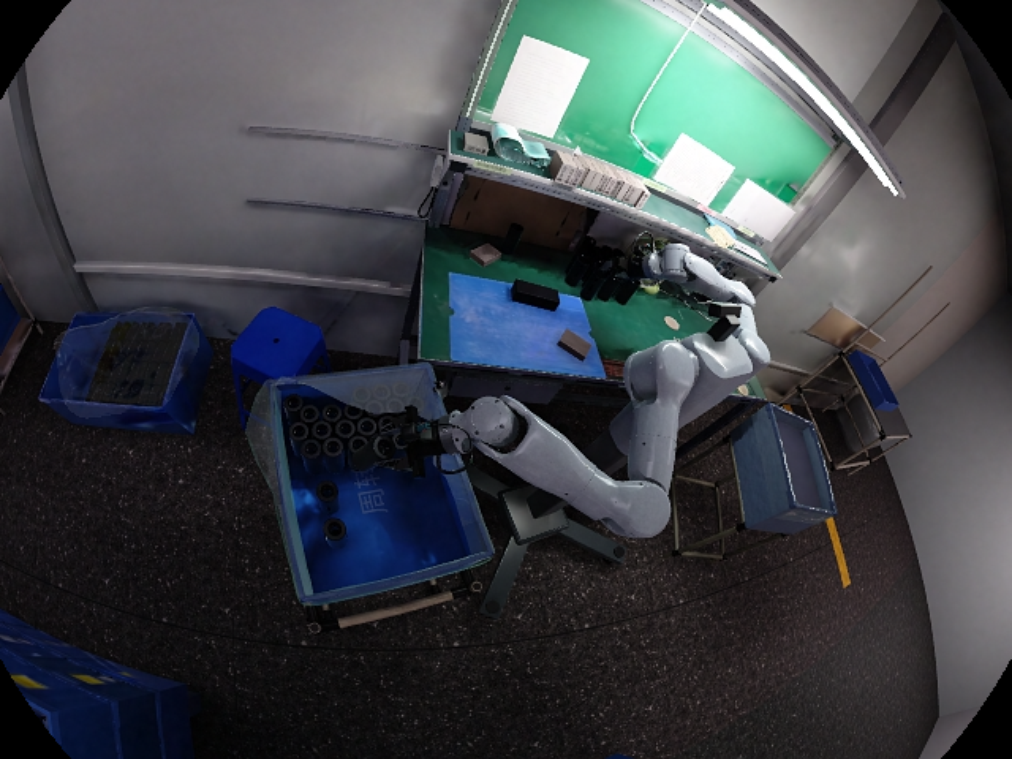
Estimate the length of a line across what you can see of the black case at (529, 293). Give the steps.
Actual size ≈ 16.4 cm
Endpoints: (510, 289), (559, 301)
Size in the image = √((559 − 510)² + (301 − 289)²) = 50 px
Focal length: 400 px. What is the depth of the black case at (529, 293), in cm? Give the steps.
Distance = focal length × actual size ÷ size in the image = 400 × 16.4 ÷ 50 = 131.2 cm
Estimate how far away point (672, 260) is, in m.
0.993
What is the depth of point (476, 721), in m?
1.193
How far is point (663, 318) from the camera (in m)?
1.547
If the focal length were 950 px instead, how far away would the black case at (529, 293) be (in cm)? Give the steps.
Distance = focal length × actual size ÷ size in the image = 950 × 16.4 ÷ 50 = 311.6 cm
